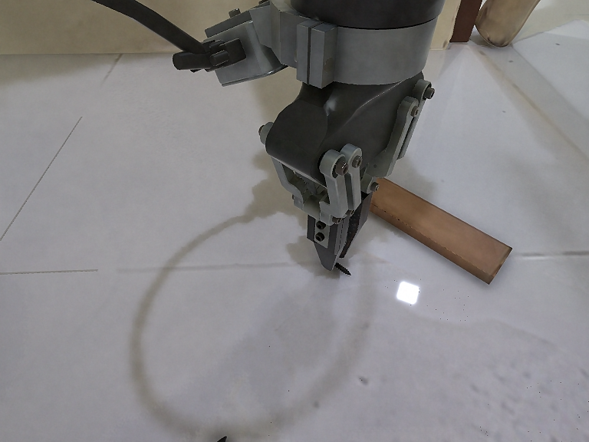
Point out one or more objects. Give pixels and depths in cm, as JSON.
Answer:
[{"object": "short brown wood strip", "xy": [461, 249], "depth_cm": 25.4}]

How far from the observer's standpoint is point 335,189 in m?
0.15

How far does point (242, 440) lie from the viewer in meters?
0.18

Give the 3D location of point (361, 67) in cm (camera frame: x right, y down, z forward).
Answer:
(2.3, -5.3, 12.6)

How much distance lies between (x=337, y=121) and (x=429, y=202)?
17.6 centimetres

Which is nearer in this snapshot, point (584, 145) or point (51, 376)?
point (51, 376)

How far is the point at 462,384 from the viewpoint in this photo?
0.20 m

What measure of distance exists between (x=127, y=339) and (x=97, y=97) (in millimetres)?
316

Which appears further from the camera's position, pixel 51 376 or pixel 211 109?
pixel 211 109

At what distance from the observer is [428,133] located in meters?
0.37

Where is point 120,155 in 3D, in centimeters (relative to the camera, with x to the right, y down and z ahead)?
(-16.4, -6.2, 34.1)

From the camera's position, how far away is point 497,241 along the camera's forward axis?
0.26 metres

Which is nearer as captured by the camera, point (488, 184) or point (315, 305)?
point (315, 305)

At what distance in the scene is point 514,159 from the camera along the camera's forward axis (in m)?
0.34

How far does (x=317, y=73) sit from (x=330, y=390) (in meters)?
0.16

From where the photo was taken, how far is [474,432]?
184 mm

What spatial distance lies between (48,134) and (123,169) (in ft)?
0.35

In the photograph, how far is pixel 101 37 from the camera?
1.596ft
